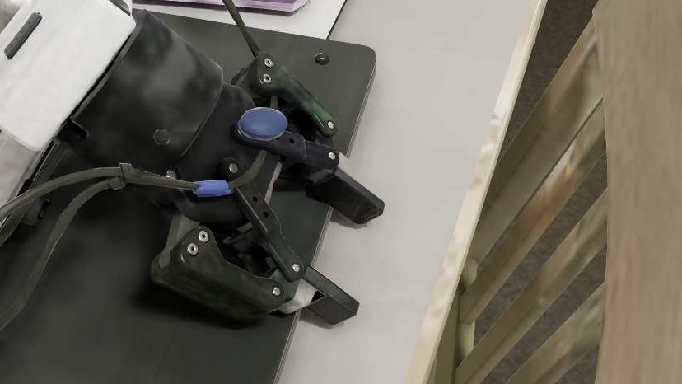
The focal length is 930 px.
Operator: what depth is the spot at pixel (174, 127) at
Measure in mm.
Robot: 412 millimetres.
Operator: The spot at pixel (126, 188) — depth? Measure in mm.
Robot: 436 millimetres.
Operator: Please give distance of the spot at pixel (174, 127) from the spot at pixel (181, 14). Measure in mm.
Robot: 254 millimetres.
